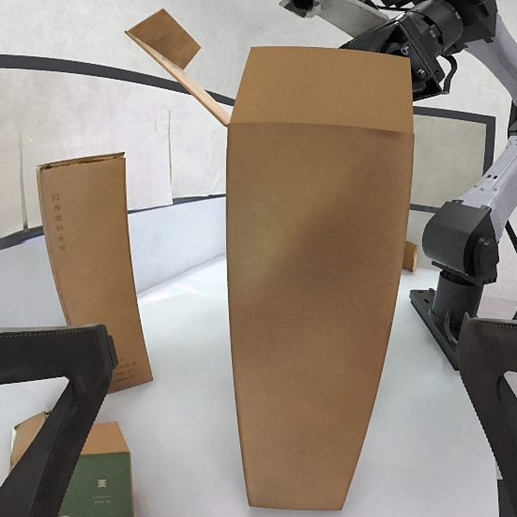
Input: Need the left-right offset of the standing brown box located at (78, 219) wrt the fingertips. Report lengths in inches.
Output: My estimate is 6.3in left.
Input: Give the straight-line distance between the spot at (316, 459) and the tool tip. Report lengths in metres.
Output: About 0.096m from the spot at (316, 459).
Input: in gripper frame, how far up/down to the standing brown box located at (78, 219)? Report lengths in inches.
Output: Move the gripper 1.0in up.
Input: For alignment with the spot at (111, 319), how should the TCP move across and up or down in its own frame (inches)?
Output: Go 5.9in left and 2.4in down.
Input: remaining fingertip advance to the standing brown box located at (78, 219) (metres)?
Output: Approximately 0.126m.
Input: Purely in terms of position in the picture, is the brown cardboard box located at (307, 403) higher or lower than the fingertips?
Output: The brown cardboard box located at (307, 403) is lower in the picture.
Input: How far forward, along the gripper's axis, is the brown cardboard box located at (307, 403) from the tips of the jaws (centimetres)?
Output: Around 3.6cm forward.
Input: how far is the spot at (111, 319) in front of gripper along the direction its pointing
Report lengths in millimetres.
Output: I'd say 139mm.
